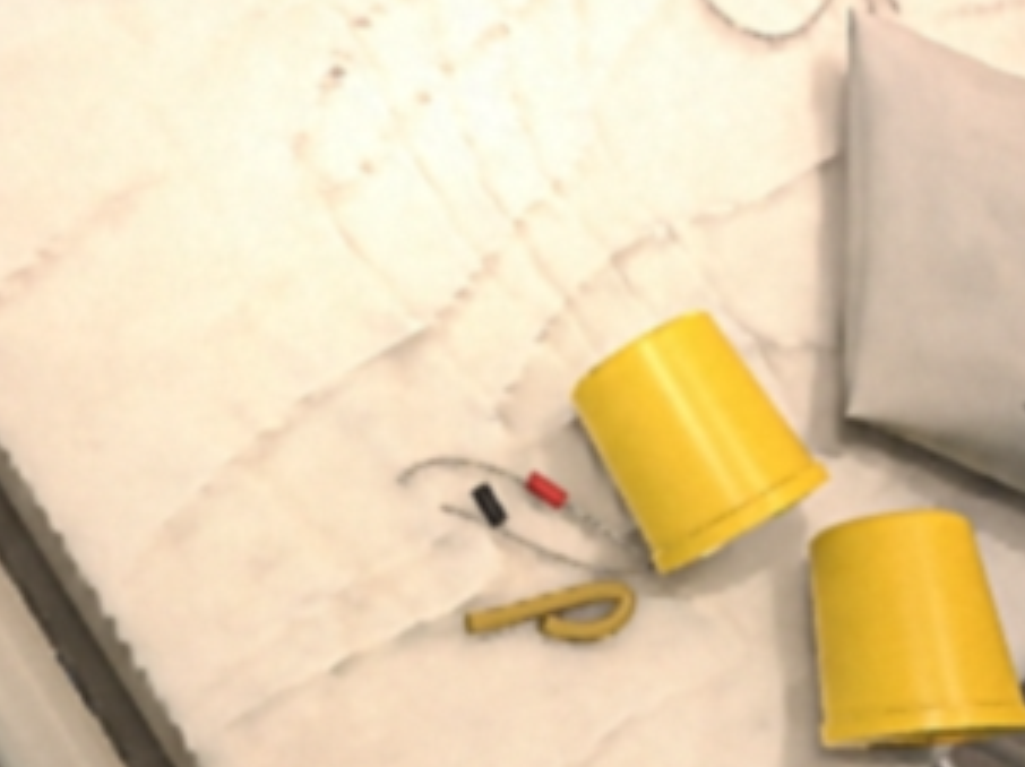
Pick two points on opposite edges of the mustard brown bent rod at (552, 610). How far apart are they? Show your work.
True size ≈ 11.6 cm
Edge pixels: (469, 610), (633, 610)
Size in the image = 633 - 469 = 164 px
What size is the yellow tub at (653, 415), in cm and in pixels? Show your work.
True size ≈ 14.1 cm
Edge pixels: (638, 337), (749, 532)
Size in the image = √((749 - 638)² + (532 - 337)²) = 224 px
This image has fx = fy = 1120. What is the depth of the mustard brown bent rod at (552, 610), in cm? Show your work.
Distance = focal length × true size / size in the image = 1120 × 11.6 / 164 = 79.2 cm
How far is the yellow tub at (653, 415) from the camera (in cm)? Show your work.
Distance = focal length × true size / size in the image = 1120 × 14.1 / 224 = 70.5 cm
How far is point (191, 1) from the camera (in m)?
0.806
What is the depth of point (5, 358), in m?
0.706
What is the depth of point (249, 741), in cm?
68.9
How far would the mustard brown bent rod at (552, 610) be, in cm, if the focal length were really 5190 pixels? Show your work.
Distance = focal length × true size / size in the image = 5190 × 11.6 / 164 = 367.1 cm
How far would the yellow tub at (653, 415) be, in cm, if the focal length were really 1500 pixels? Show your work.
Distance = focal length × true size / size in the image = 1500 × 14.1 / 224 = 94.4 cm
